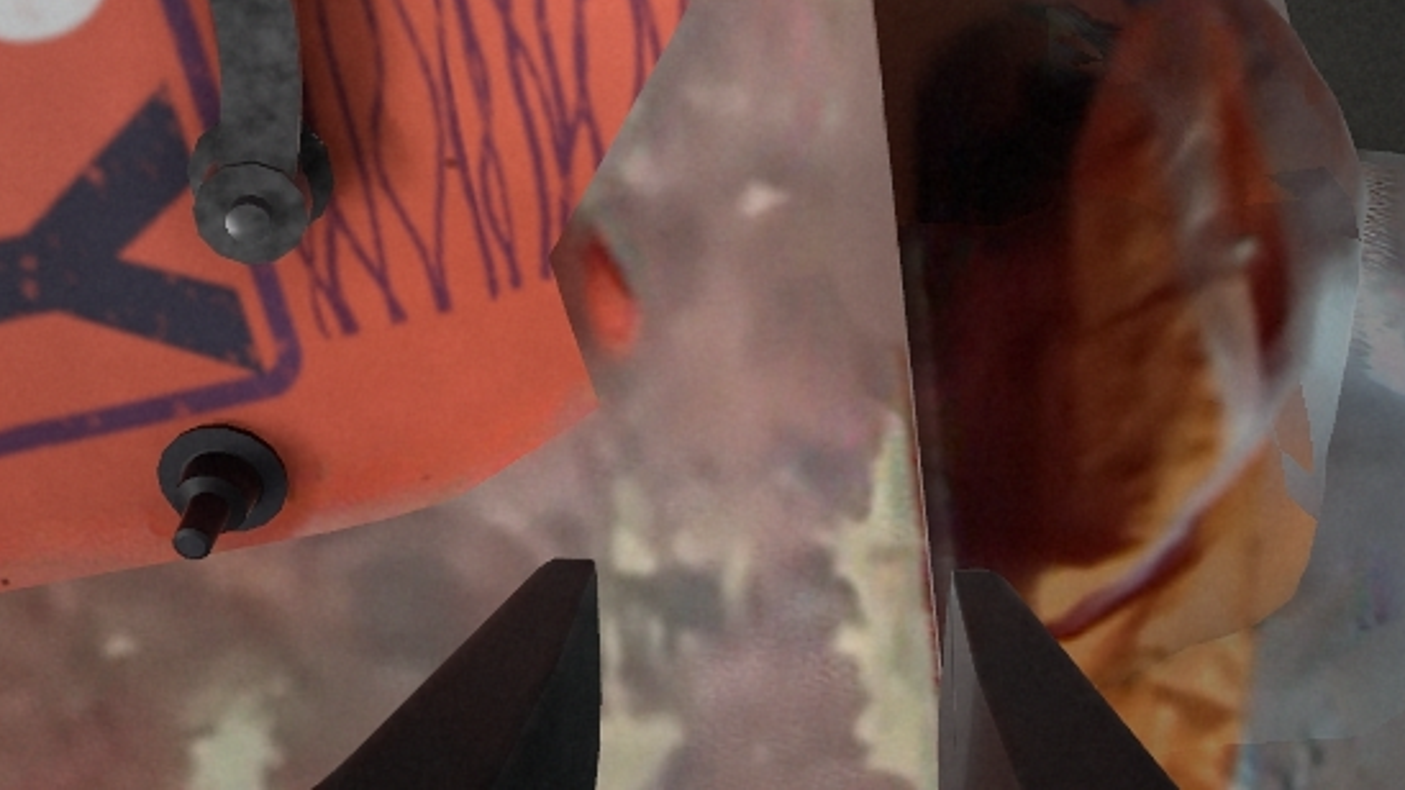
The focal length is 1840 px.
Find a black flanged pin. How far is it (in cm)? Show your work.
Position in the image: (208, 486)
Edge pixels: (171, 506), (273, 451)
Apparent size = sqrt((273 - 171)^2 + (506 - 451)^2) = 116 px
Physical size: about 1.2 cm
Depth = focal length * physical size / apparent size = 1840 * 1.2 / 116 = 19.0 cm
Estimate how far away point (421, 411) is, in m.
0.203
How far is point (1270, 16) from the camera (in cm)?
64.1
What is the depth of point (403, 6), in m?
0.180
